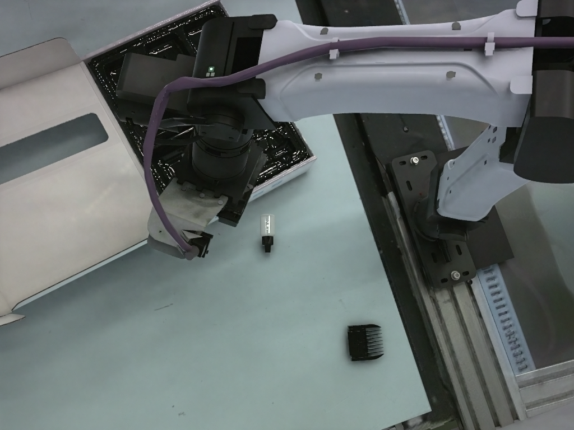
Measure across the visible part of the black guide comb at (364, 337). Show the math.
True size ≈ 4.9 cm
Opposite edges: (363, 324), (367, 360)
Apparent size = √((367 − 363)² + (360 − 324)²) = 36 px
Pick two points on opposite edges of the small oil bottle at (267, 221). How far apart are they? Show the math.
True size ≈ 3.1 cm
Opposite edges: (267, 213), (267, 235)
Apparent size = 235 − 213 = 22 px
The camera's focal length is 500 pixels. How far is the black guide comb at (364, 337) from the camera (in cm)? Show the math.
Distance = focal length × true size / apparent size = 500 × 4.9 / 36 = 68.1 cm
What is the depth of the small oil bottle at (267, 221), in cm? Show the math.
Distance = focal length × true size / apparent size = 500 × 3.1 / 22 = 70.5 cm
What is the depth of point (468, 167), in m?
0.487
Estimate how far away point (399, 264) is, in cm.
75.1
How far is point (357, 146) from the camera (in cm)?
78.1
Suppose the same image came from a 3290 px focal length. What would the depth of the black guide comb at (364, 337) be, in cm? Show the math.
Distance = focal length × true size / apparent size = 3290 × 4.9 / 36 = 447.8 cm
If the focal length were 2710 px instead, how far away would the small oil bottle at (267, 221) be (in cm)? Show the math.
Distance = focal length × true size / apparent size = 2710 × 3.1 / 22 = 381.9 cm
